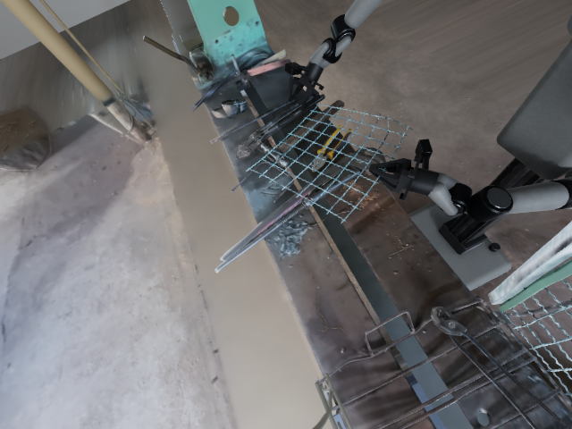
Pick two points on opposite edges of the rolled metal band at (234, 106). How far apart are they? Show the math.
Actual size ≈ 8.9 cm
Edges: (224, 110), (246, 102)
Size in pixels = √((246 − 224)² + (110 − 102)²) = 23 px
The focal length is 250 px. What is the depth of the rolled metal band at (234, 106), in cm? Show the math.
Depth = focal length × actual size / size in pixels = 250 × 8.9 / 23 = 96.7 cm
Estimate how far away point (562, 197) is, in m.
0.51
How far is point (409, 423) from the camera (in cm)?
46.7
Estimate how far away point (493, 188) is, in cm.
51.5
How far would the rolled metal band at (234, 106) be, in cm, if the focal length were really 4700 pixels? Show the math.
Depth = focal length × actual size / size in pixels = 4700 × 8.9 / 23 = 1818.7 cm
